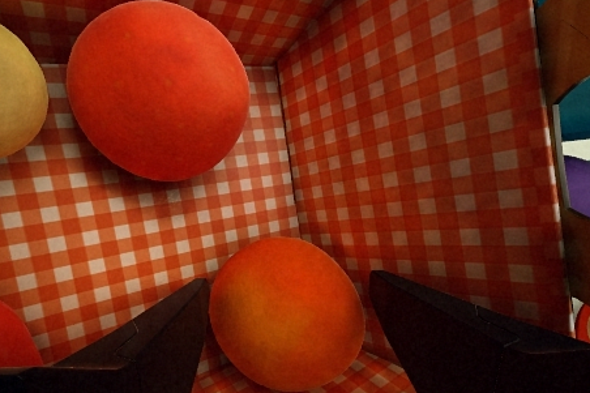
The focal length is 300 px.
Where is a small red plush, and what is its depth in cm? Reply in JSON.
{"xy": [166, 88], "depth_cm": 7.0}
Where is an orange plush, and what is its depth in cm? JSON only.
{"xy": [299, 302], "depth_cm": 9.4}
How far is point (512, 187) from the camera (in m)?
0.081
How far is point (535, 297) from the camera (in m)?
0.082
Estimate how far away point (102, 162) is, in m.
0.108
